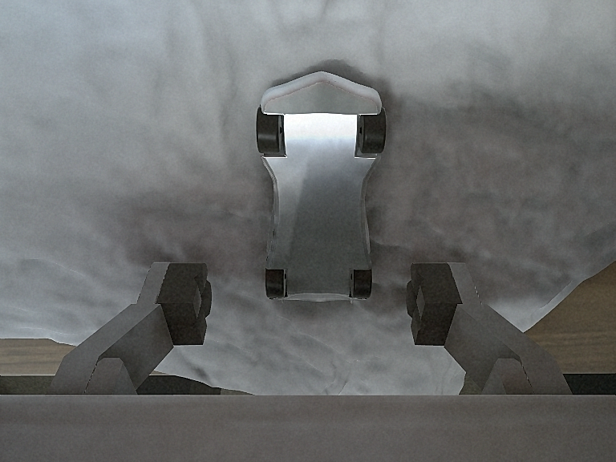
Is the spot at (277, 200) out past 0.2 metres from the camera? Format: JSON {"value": false}
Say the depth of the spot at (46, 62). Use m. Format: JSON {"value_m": 0.10}
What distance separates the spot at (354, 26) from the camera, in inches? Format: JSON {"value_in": 4}
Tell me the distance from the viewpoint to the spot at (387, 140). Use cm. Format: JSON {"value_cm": 12}
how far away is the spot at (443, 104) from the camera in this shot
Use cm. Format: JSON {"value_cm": 11}
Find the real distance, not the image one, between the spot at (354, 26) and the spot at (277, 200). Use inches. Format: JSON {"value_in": 2}
